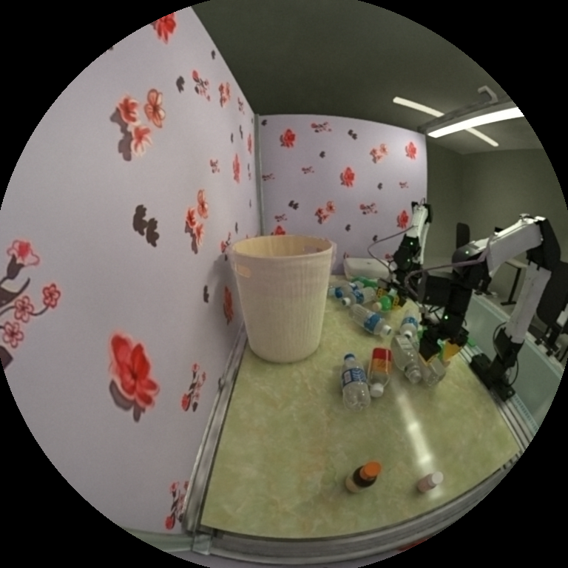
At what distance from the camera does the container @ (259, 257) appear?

0.390 m

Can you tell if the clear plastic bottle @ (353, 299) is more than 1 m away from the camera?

nope

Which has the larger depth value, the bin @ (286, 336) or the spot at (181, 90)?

the bin @ (286, 336)

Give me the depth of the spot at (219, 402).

0.407 m

